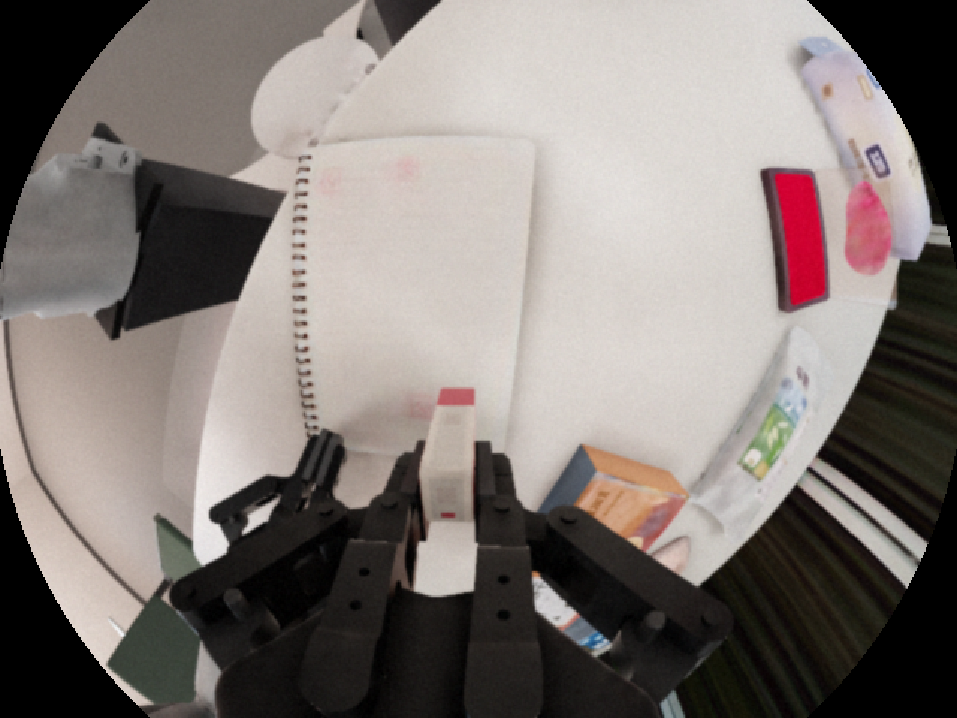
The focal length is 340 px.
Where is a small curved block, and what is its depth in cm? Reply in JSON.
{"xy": [441, 458], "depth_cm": 9.7}
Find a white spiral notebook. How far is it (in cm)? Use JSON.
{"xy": [399, 283], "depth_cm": 19.3}
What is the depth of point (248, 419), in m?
0.228
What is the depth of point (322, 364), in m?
0.207
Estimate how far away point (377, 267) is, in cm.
19.0
